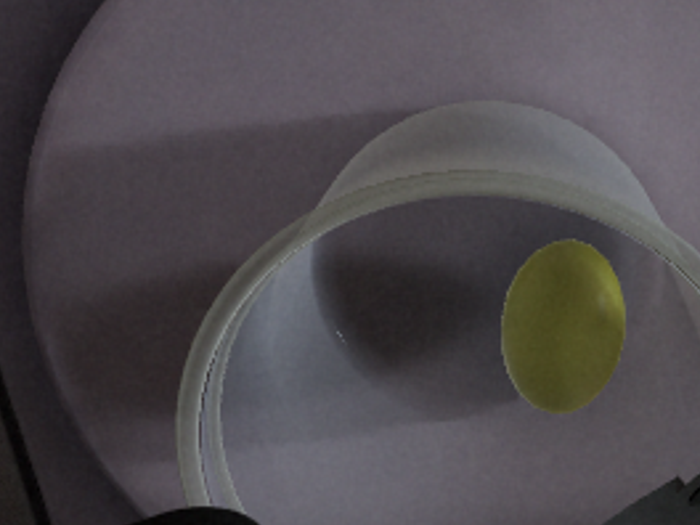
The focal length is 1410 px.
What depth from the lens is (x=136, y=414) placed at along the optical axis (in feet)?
0.82

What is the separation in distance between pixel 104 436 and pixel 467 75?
93 mm

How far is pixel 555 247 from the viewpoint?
216 mm

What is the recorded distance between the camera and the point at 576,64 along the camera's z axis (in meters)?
0.22

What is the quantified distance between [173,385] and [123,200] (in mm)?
35

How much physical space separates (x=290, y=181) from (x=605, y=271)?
5.3 cm

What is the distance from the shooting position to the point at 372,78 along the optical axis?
22.2cm

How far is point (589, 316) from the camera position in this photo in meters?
0.21

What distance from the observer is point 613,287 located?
0.21 metres

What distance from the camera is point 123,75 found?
22.7 centimetres

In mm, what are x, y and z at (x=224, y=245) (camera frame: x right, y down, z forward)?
(-21, -3, 236)

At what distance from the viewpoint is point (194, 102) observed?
0.745 ft

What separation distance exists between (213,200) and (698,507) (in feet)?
0.39

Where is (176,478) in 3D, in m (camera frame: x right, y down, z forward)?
(-0.031, 0.039, 0.255)

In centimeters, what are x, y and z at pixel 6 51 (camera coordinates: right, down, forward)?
(-6.0, -3.7, 24.5)

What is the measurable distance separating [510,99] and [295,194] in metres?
0.04

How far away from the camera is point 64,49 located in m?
0.24

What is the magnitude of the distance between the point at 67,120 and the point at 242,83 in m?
0.03
